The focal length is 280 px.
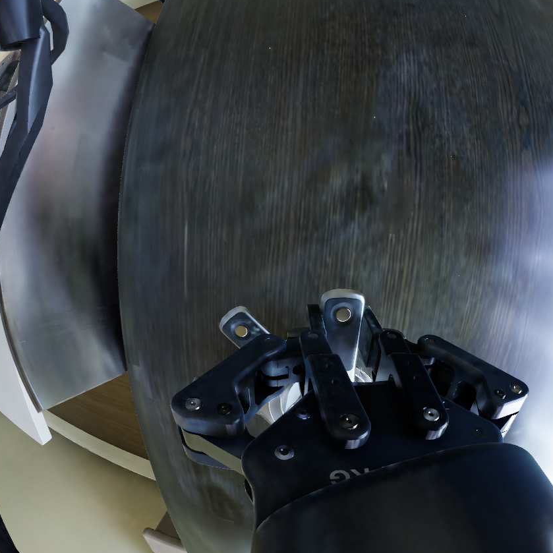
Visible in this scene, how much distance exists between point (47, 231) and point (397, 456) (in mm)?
337

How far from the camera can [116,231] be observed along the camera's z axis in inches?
12.40

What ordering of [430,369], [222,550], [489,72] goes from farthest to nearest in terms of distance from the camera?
[222,550] → [489,72] → [430,369]

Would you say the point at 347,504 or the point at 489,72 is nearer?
the point at 347,504

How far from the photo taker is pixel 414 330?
0.221 metres

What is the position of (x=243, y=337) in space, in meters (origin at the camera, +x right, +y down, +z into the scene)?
(-0.023, 0.042, 0.190)

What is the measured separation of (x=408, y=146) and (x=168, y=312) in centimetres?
26.7

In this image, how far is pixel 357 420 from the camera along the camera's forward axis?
0.219 feet

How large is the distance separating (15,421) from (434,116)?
771mm

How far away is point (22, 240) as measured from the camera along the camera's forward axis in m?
0.199

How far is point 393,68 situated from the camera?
0.619 ft

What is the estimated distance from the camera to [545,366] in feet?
0.647

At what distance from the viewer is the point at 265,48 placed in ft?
0.675

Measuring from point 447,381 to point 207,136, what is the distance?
258 mm

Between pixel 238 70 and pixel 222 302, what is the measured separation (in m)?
0.220

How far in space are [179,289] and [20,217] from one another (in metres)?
0.191

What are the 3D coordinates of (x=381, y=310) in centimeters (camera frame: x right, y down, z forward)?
(8.9, 2.9, 22.4)

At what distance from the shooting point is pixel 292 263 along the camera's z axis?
0.761 feet

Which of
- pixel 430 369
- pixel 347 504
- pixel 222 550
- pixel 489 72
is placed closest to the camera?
pixel 347 504

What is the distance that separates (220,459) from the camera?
0.244ft

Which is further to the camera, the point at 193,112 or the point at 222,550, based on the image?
the point at 222,550

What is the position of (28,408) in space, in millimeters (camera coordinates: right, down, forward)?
(-405, 209, 290)

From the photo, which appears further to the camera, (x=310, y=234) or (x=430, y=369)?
(x=310, y=234)
